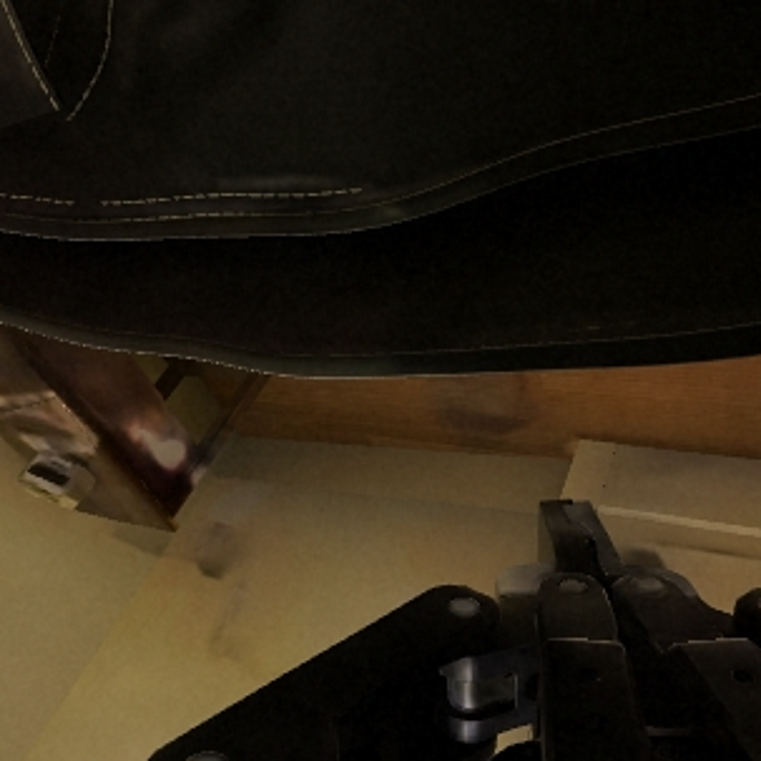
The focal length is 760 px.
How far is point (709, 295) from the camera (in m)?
0.153
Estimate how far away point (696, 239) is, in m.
0.169
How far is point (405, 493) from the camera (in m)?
2.116
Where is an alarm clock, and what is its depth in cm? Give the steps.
Pixel: (43, 483)
Edges: (25, 467), (86, 492)
Span in the image = √((86 − 25)² + (492 − 467)²) = 66 px
Actual span ≈ 13.8 cm
Distance = focal length × actual span ÷ span in the image = 760 × 13.8 ÷ 66 = 158.9 cm
